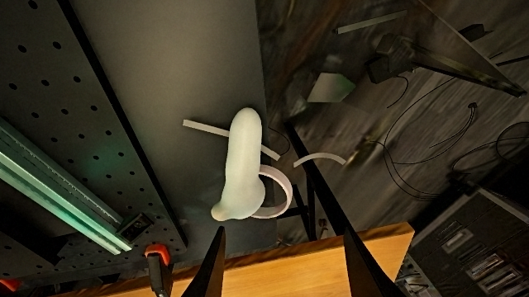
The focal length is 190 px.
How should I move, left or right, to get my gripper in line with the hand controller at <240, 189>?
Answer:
Left.
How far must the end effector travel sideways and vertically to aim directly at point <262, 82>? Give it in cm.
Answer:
1.5 cm to the left / 7.2 cm up.
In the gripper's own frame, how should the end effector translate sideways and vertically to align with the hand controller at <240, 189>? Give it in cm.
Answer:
3.8 cm to the left / 3.3 cm down.
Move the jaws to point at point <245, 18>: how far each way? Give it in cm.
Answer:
2.9 cm to the left / 12.5 cm up.
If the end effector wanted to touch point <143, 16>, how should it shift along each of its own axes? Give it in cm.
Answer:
11.1 cm to the left / 12.5 cm up / 10.6 cm forward.
